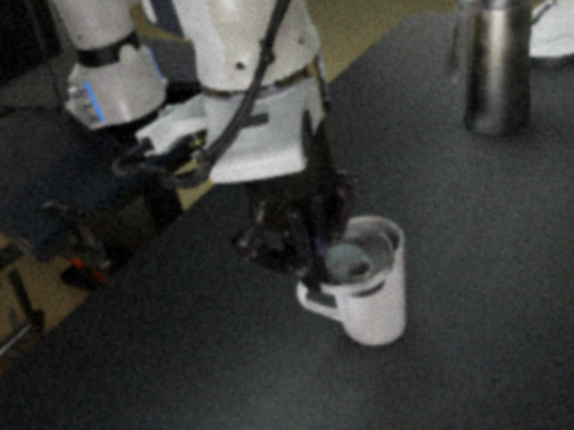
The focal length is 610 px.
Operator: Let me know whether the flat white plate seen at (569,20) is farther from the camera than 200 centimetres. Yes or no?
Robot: No
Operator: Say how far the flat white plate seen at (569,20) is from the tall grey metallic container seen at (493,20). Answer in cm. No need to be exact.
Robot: 40 centimetres
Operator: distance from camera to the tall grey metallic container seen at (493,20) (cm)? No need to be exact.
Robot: 88 centimetres
